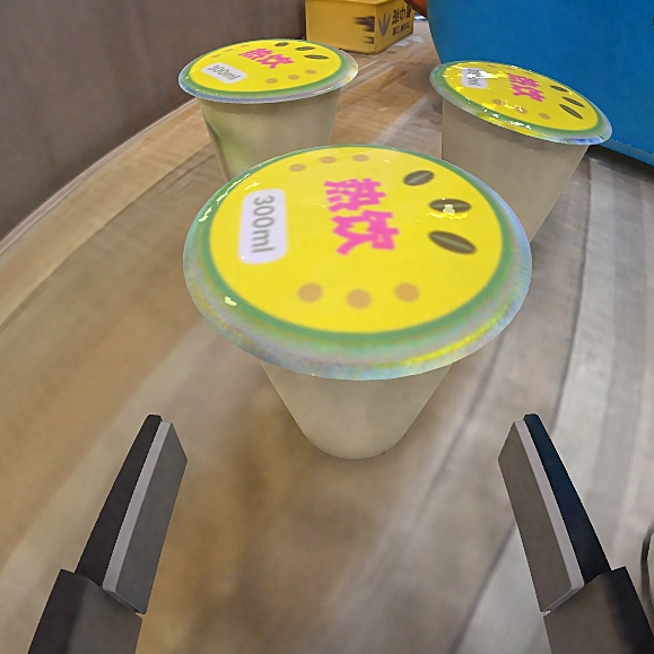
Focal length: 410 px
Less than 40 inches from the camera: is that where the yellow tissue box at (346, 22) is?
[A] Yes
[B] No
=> A
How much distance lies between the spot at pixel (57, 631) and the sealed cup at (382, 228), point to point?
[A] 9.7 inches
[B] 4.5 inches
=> B
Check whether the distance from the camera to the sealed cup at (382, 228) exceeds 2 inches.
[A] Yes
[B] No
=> A
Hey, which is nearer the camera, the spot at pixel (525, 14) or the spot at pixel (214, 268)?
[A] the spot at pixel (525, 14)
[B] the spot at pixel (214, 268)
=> B
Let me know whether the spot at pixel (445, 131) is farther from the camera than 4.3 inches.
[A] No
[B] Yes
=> B
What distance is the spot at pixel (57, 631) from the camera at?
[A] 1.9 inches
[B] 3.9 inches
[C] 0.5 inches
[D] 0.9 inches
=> A
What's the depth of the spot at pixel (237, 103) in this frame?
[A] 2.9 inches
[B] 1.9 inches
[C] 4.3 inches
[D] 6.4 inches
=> D
